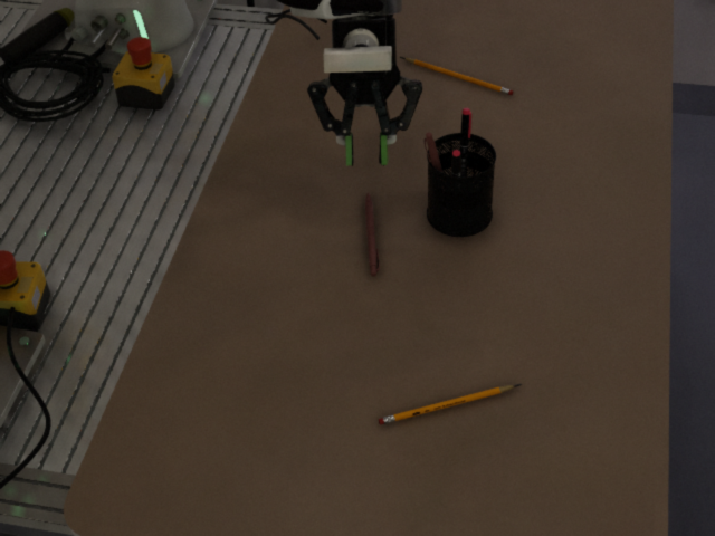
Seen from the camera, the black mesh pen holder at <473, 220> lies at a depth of 1.3 m.
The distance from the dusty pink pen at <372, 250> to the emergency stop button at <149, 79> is 0.6 m.
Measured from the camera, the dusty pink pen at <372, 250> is 1.3 m away.
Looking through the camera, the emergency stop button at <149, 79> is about 1.7 m away.
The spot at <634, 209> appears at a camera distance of 1.4 m.
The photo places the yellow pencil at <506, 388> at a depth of 1.2 m.
